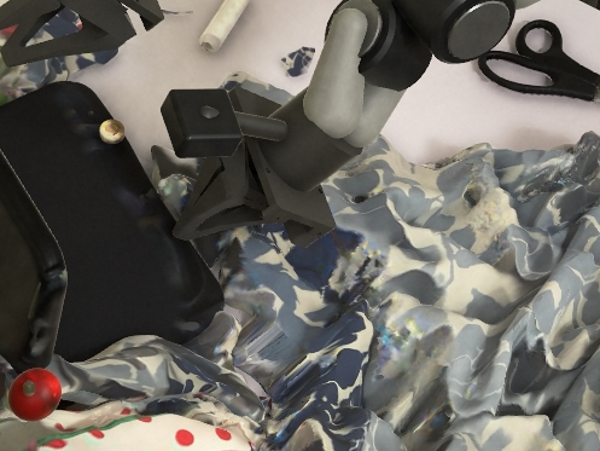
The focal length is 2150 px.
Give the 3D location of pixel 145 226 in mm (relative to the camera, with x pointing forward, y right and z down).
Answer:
(1514, -109, 1)

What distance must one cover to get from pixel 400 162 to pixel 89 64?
0.801 ft

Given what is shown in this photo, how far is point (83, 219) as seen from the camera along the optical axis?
1.515 metres

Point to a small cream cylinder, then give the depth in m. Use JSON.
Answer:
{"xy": [234, 11], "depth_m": 1.621}

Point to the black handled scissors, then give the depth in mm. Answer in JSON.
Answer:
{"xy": [566, 71], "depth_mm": 1608}

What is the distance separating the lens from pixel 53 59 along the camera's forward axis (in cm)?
159.2

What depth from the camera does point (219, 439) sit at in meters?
1.400

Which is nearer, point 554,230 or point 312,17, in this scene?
point 554,230

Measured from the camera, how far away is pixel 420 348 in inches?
57.00

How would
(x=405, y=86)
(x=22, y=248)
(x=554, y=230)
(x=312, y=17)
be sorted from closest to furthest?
(x=22, y=248) → (x=405, y=86) → (x=554, y=230) → (x=312, y=17)

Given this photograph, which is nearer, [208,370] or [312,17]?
[208,370]

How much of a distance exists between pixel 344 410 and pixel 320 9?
0.366 meters

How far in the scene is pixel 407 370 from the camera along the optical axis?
1453 millimetres

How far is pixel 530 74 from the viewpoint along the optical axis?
1619 mm

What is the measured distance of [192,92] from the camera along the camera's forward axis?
1.375 metres

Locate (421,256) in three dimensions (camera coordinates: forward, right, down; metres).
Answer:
(1.488, 0.084, 0.022)

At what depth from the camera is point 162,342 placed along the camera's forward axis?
4.789 ft

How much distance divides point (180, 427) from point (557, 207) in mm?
322

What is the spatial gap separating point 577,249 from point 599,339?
0.249 ft

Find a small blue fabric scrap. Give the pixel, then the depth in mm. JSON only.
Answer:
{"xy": [297, 59], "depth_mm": 1615}
